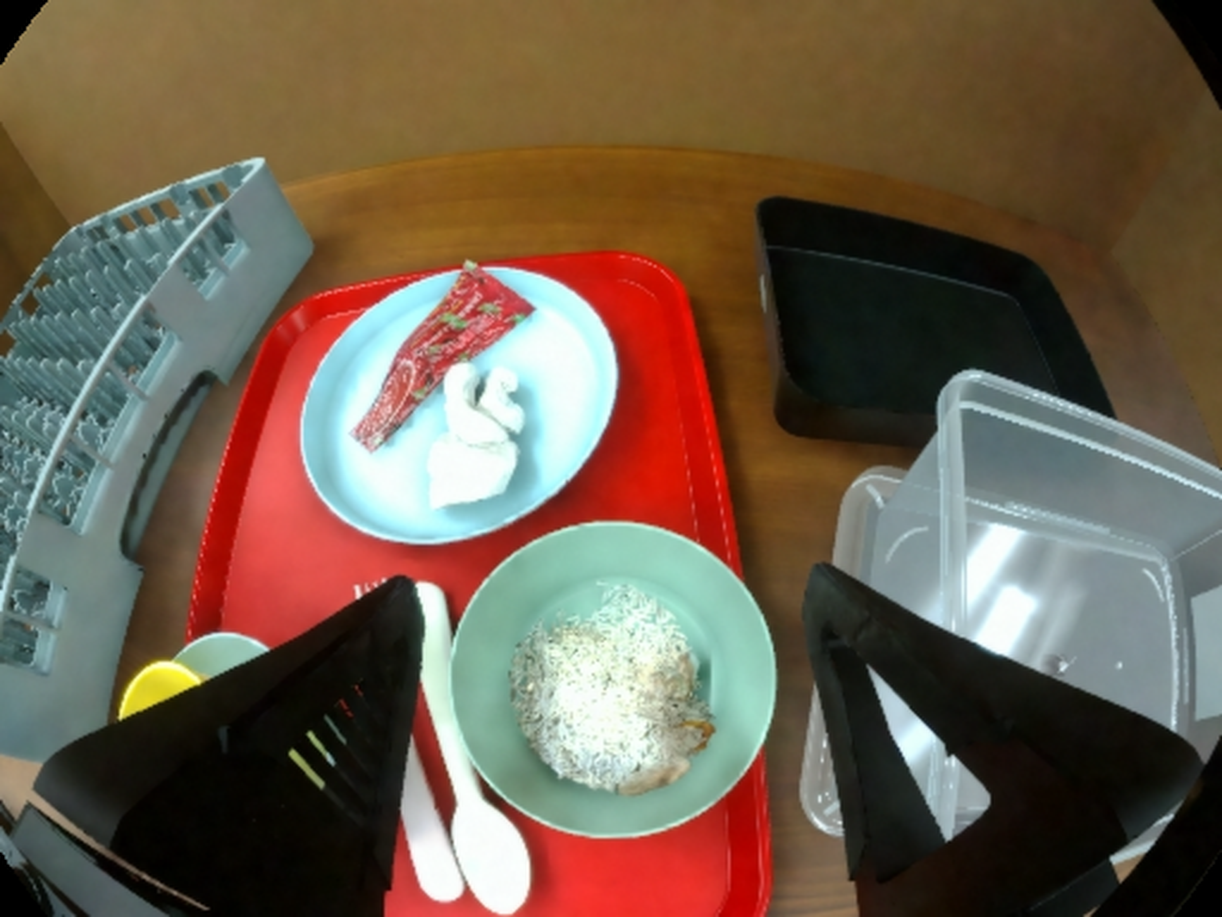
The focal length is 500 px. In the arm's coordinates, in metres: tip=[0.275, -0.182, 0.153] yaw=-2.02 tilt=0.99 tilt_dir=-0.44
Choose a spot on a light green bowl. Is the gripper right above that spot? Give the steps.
Light green bowl: pixel (483, 696)
Going straight down, the gripper lands at: (619, 657)
Error right in the image ~ -0.055 m
Error up in the image ~ -0.018 m
Image right, in the arm's axes = (cos(yaw), sin(yaw)) = (cos(-2.02), sin(-2.02)) = (-0.434, -0.901)
Image up, in the arm's axes = (-sin(yaw), cos(yaw)) = (0.901, -0.434)
Move = error right * image right + error up * image up = -0.055 * (-0.434, -0.901) + (-0.018) * (0.901, -0.434) = (0.008, 0.057) m
New position = tip + move = (0.275, -0.182) + (0.008, 0.057) = (0.283, -0.125) m
Length of the move = sqrt(0.008**2 + 0.057**2) = 0.058 m
Lined up (within 0.02 m)? 0.058 >= 0.02, so no
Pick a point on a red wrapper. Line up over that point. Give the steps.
Red wrapper: pixel (471, 333)
Going straight down, the gripper lands at: (619, 657)
Error right in the image ~ -0.083 m
Error up in the image ~ 0.186 m
Image right, in the arm's axes = (cos(yaw), sin(yaw)) = (cos(-2.02), sin(-2.02)) = (-0.434, -0.901)
Image up, in the arm's axes = (-sin(yaw), cos(yaw)) = (0.901, -0.434)
Move = error right * image right + error up * image up = -0.083 * (-0.434, -0.901) + 0.186 * (0.901, -0.434) = (0.204, -0.006) m
New position = tip + move = (0.275, -0.182) + (0.204, -0.006) = (0.479, -0.188) m
Length of the move = sqrt(0.204**2 + (-0.006)**2) = 0.204 m
Lined up before moving (within 0.02 m)? 0.204 >= 0.02, so no
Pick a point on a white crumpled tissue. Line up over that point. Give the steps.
White crumpled tissue: pixel (457, 457)
Going straight down, the gripper lands at: (619, 657)
Error right in the image ~ -0.079 m
Error up in the image ~ 0.100 m
Image right, in the arm's axes = (cos(yaw), sin(yaw)) = (cos(-2.02), sin(-2.02)) = (-0.434, -0.901)
Image up, in the arm's axes = (-sin(yaw), cos(yaw)) = (0.901, -0.434)
Move = error right * image right + error up * image up = -0.079 * (-0.434, -0.901) + 0.100 * (0.901, -0.434) = (0.124, 0.028) m
New position = tip + move = (0.275, -0.182) + (0.124, 0.028) = (0.399, -0.154) m
Length of the move = sqrt(0.124**2 + 0.028**2) = 0.127 m
Lined up before moving (within 0.02 m)? 0.127 >= 0.02, so no
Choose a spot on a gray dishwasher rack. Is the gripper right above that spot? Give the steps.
Gray dishwasher rack: pixel (230, 297)
Going straight down, the gripper lands at: (619, 657)
Error right in the image ~ -0.289 m
Error up in the image ~ 0.235 m
Image right, in the arm's axes = (cos(yaw), sin(yaw)) = (cos(-2.02), sin(-2.02)) = (-0.434, -0.901)
Image up, in the arm's axes = (-sin(yaw), cos(yaw)) = (0.901, -0.434)
Move = error right * image right + error up * image up = -0.289 * (-0.434, -0.901) + 0.235 * (0.901, -0.434) = (0.337, 0.158) m
New position = tip + move = (0.275, -0.182) + (0.337, 0.158) = (0.612, -0.024) m
Length of the move = sqrt(0.337**2 + 0.158**2) = 0.372 m
Lined up (within 0.02 m)? 0.372 >= 0.02, so no
